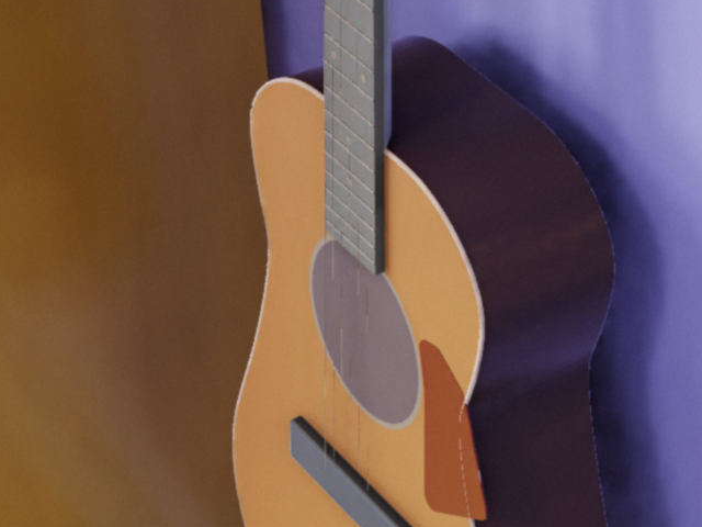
> Estimate the camera's range to the surface at (505, 458).
A. 1.0 m
B. 1.7 m
C. 2.7 m
B.
> Can you tell how far the brown acoustic guitar at (440, 266) is from the camera?
A. 3.4 m
B. 0.7 m
C. 1.6 m
C.
> What's the camera depth reading for the surface at (231, 360)?
A. 2.1 m
B. 6.7 m
C. 3.8 m
D. 11.8 m
A.
> Say which is more distant from the camera: the surface at (192, 452) or the surface at (417, 284).
A. the surface at (417, 284)
B. the surface at (192, 452)
B.
> Estimate how far from the lens the surface at (303, 525) is.
A. 3.0 m
B. 1.9 m
B.
> How far would I have to move to get from the brown acoustic guitar at (440, 266) to the surface at (108, 332) in a straight line?
A. 0.2 m
B. 0.9 m
C. 0.3 m
D. 0.5 m
D.
> Please tell me the depth of the surface at (331, 397) as seen from the camera.
A. 0.8 m
B. 1.8 m
B.
> What is the distance between the camera and the surface at (108, 332)?
A. 2.0 m
B. 1.4 m
C. 0.9 m
A.
